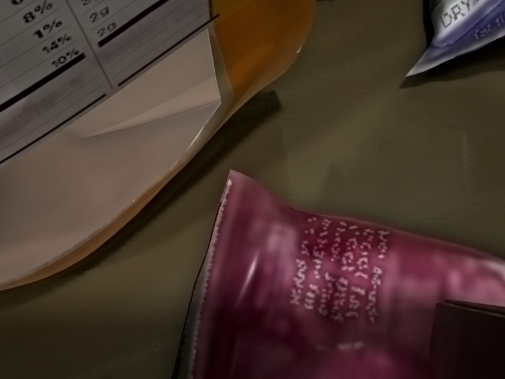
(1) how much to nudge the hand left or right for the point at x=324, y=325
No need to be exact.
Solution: Right: 2 cm
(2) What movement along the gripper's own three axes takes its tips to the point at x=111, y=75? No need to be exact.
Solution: Left: 1 cm / up: 4 cm / forward: 1 cm
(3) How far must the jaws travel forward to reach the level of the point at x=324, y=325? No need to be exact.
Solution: 2 cm
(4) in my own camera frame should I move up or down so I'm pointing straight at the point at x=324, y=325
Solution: Down
